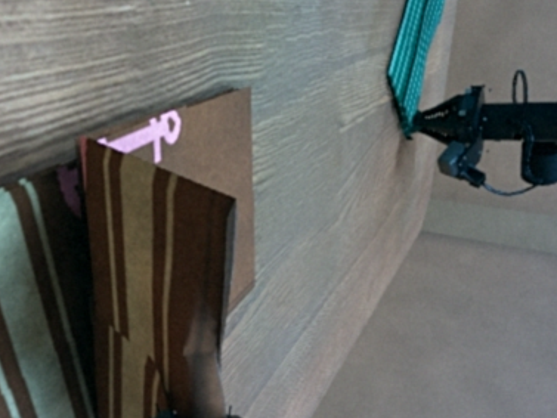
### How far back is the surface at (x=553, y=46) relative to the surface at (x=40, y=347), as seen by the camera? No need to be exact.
That's about 0.89 metres.

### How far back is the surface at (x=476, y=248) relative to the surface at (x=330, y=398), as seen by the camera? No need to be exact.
That's about 0.45 metres.

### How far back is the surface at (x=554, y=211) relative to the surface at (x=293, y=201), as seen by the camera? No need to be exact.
That's about 0.71 metres.

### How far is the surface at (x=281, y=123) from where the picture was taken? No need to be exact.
0.43 metres, roughly.

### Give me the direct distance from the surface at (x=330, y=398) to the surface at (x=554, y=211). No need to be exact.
About 0.75 metres, straight-line.

